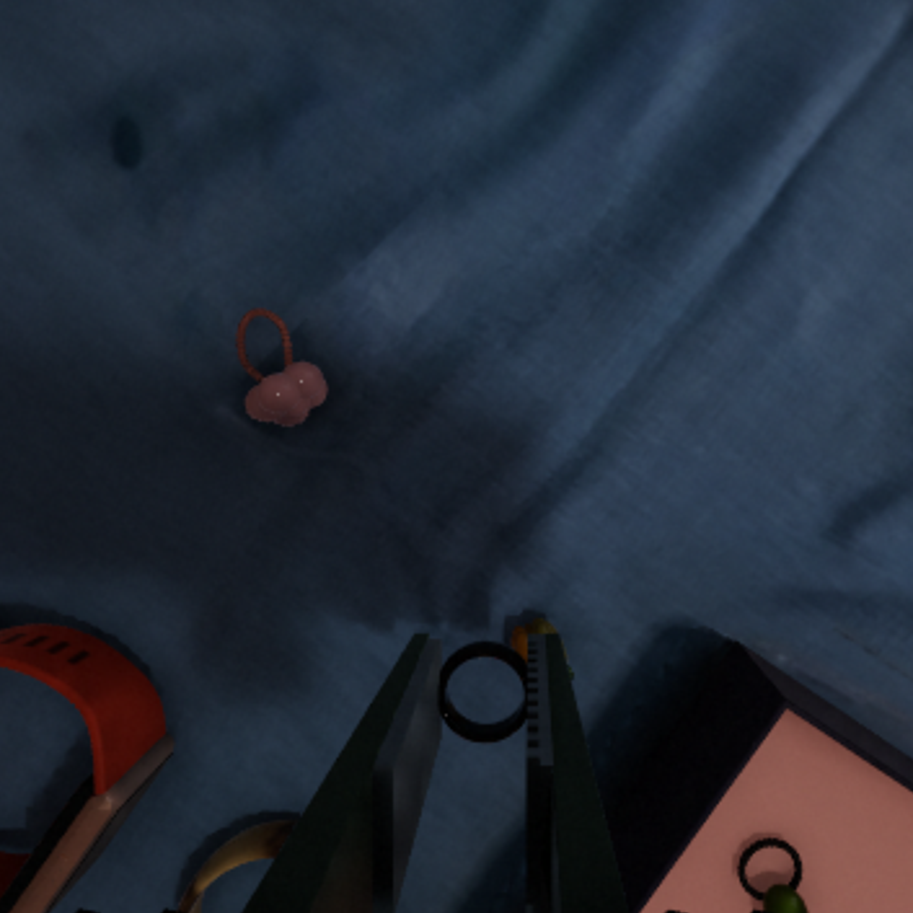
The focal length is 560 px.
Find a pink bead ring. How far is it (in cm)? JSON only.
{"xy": [275, 394], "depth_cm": 14.0}
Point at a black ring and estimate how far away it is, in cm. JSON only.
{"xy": [459, 658], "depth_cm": 12.3}
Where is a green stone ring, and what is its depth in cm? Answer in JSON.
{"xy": [792, 901], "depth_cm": 16.1}
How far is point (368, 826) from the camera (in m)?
0.08
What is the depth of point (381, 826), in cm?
8.3
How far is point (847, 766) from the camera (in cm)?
16.8
